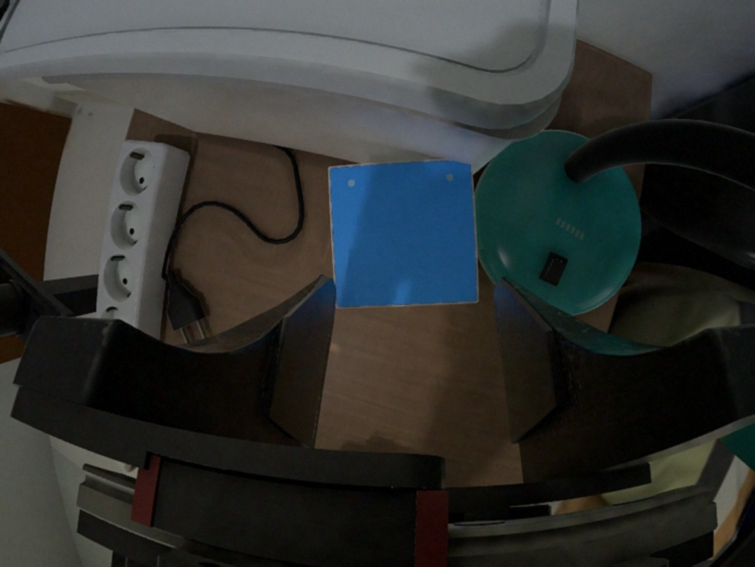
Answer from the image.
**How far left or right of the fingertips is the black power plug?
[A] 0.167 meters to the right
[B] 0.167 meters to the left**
[B]

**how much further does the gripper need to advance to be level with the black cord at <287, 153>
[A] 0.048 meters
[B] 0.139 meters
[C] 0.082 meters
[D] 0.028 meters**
[B]

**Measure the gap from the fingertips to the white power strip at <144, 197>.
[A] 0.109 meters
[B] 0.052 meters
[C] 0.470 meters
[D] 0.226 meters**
[D]

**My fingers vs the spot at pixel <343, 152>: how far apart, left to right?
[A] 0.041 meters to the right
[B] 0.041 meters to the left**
[B]

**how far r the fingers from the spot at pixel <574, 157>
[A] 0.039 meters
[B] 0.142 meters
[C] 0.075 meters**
[B]

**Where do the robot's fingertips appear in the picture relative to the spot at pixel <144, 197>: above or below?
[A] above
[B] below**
[B]

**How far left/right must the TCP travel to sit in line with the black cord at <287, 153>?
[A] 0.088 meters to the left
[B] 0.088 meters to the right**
[A]

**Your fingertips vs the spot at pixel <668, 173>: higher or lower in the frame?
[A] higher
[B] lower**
[B]

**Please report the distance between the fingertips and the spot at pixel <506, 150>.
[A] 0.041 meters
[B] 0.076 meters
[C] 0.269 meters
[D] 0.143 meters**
[D]

